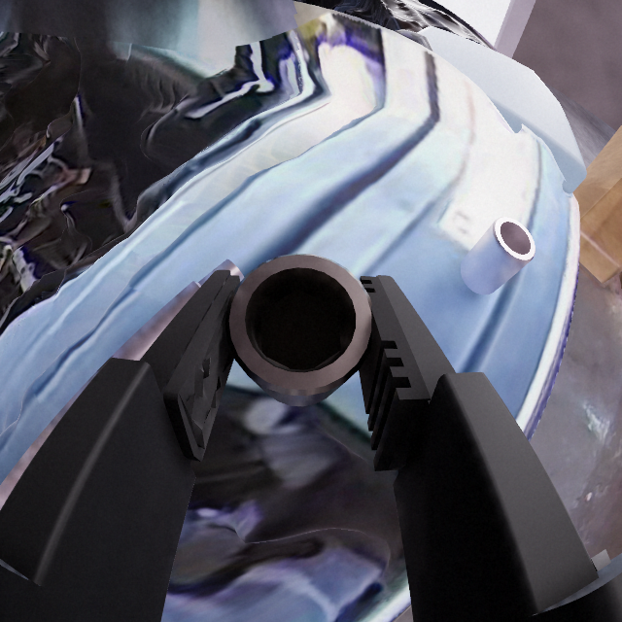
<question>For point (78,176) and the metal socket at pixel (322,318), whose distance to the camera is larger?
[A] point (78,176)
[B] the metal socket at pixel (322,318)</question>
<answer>[A]</answer>
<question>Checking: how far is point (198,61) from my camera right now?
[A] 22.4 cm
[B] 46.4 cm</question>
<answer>[A]</answer>
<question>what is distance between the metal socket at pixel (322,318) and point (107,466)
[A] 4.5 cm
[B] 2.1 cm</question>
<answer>[A]</answer>
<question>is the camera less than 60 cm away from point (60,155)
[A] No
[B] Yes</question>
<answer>[B]</answer>
